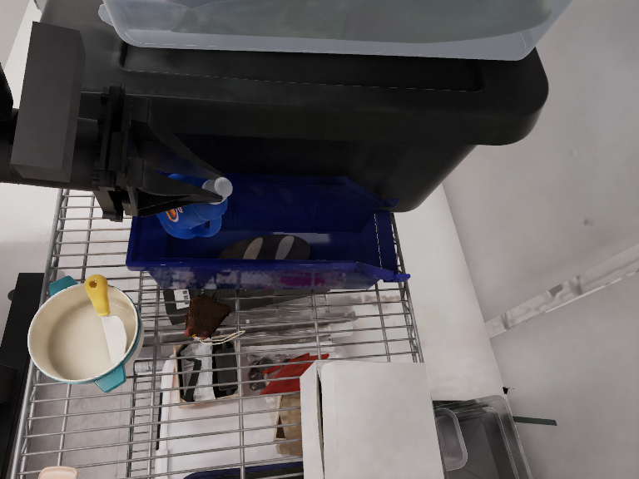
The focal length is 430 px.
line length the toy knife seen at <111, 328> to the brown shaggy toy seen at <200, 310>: 11.3 cm
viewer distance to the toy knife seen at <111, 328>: 56.4 cm
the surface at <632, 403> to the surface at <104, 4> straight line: 119.7 cm
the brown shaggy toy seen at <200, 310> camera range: 59.0 cm
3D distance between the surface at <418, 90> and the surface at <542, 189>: 87.9 cm
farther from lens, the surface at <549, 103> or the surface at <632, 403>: the surface at <549, 103>
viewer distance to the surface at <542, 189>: 118.5 cm
